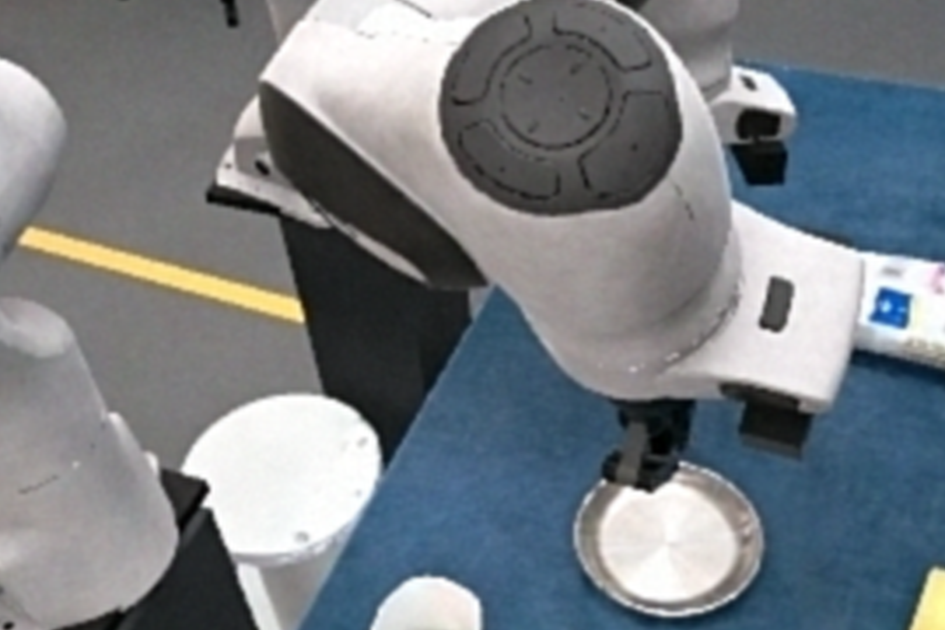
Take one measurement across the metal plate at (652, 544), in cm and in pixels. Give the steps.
True span ≈ 13.9 cm
Edges: (581, 566), (759, 519)
Span in pixels = √((759 − 581)² + (566 − 519)²) = 184 px
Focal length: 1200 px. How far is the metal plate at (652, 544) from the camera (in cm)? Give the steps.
Depth = focal length × true span / span in pixels = 1200 × 13.9 / 184 = 90.7 cm
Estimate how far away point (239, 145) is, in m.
1.235
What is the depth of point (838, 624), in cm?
84.8
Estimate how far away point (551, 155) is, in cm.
34.1
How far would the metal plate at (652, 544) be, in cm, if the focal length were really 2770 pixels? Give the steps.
Depth = focal length × true span / span in pixels = 2770 × 13.9 / 184 = 209.3 cm
